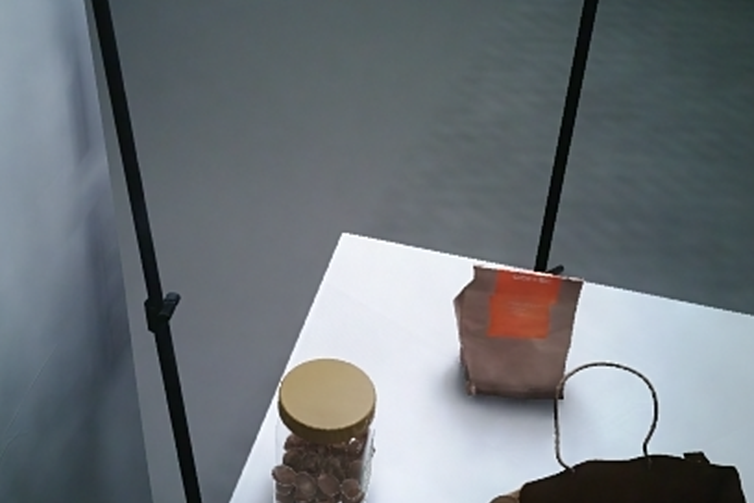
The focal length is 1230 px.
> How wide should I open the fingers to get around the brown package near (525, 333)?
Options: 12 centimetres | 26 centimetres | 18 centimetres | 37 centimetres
12 centimetres
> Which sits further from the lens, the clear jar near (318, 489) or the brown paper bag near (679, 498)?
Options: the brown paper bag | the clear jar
the clear jar
